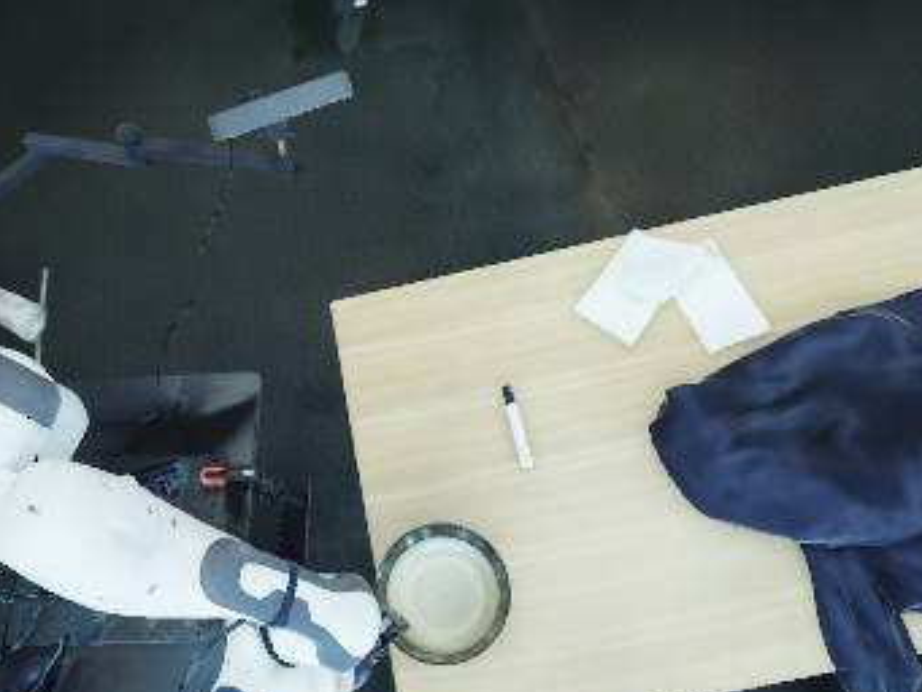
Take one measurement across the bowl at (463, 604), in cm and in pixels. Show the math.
Actual size ≈ 20.1 cm
Edges: (417, 527), (472, 659)
Size in pixels = √((472 − 417)² + (659 − 527)²) = 143 px
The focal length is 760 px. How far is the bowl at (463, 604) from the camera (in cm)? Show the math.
Distance = focal length × actual size / size in pixels = 760 × 20.1 / 143 = 106.8 cm
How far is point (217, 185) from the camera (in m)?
2.55
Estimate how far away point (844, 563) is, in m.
1.10
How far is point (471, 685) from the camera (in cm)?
111.3
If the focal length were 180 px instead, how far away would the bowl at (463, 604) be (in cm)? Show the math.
Distance = focal length × actual size / size in pixels = 180 × 20.1 / 143 = 25.3 cm
